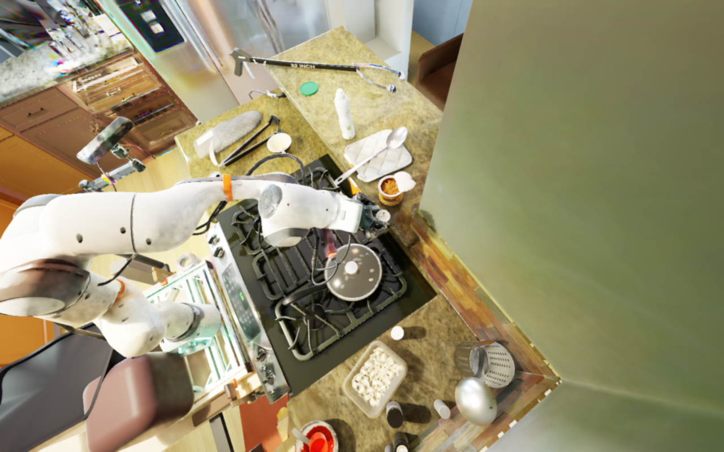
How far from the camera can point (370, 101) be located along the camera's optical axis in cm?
111.3

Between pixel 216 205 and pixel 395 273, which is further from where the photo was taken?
pixel 216 205

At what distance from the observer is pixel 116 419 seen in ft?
2.353

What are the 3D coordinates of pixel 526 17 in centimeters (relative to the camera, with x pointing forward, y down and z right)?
(25.1, -20.6, 16.2)

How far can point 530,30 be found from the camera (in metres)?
0.254

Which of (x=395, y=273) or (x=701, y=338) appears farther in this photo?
(x=395, y=273)

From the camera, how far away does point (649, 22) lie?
186 millimetres

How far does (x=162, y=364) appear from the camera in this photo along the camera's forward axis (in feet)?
2.779

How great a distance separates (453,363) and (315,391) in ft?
1.502

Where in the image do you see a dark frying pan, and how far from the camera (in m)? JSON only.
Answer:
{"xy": [287, 300], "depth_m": 0.847}

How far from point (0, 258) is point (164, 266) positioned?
874 millimetres

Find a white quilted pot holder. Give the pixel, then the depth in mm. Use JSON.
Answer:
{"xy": [375, 169], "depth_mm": 942}

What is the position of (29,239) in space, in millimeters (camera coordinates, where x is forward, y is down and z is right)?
(398, 21, -518)

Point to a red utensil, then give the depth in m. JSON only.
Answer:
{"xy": [322, 446], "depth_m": 0.762}

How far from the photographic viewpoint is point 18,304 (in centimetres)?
37.3

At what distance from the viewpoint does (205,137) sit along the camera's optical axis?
1284mm

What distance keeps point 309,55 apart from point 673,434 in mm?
1610

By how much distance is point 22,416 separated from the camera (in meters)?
0.736

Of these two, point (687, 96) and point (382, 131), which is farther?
point (382, 131)

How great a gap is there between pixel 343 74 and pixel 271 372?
50.05 inches
